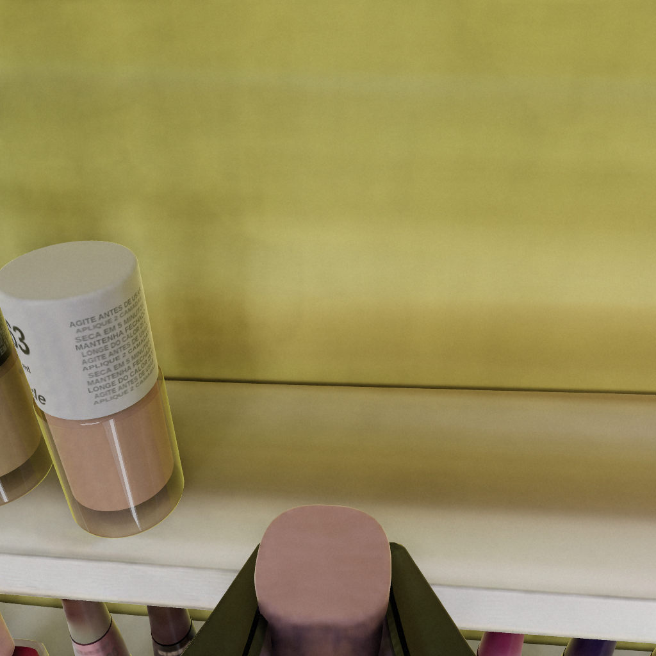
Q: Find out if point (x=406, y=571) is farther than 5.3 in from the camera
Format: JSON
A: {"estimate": false}
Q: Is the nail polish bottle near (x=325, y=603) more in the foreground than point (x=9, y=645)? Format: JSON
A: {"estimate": true}
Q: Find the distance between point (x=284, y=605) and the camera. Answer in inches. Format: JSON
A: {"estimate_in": 3}
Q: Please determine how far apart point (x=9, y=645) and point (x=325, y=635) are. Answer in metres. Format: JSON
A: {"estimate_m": 0.21}
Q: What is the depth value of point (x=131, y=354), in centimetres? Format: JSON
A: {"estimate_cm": 12}
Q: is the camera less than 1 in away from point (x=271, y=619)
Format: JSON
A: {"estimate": false}
